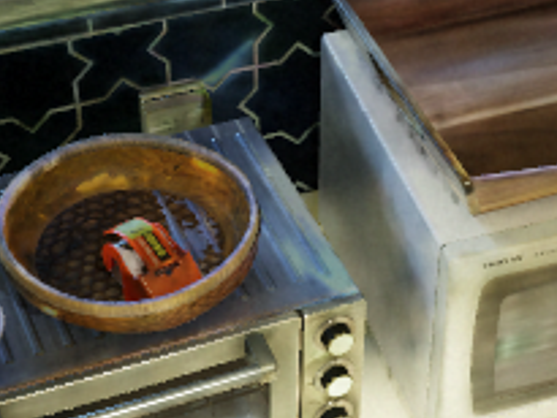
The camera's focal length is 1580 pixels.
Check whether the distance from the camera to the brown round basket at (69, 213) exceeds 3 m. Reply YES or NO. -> NO.
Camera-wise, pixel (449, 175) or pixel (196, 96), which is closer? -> Checking pixel (449, 175) against pixel (196, 96), the one with less depth is pixel (449, 175).
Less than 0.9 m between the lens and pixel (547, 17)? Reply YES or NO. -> NO.
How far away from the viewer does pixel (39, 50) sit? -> In this image, the depth of pixel (39, 50) is roughly 1.76 m.
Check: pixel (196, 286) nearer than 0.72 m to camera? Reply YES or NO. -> NO.
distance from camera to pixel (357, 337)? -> The range from the camera to pixel (357, 337) is 1.57 m.
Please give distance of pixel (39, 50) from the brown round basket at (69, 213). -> Pixel (39, 50) and the brown round basket at (69, 213) are 0.23 m apart.
